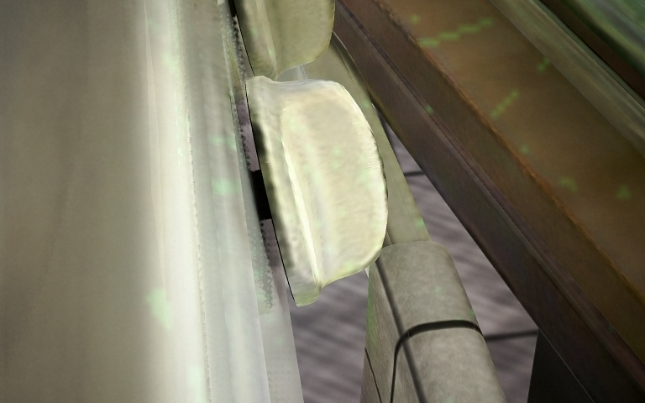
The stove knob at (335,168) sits 0.271 meters from the camera.
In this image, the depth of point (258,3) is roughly 0.326 meters.
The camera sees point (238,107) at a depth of 0.267 meters.
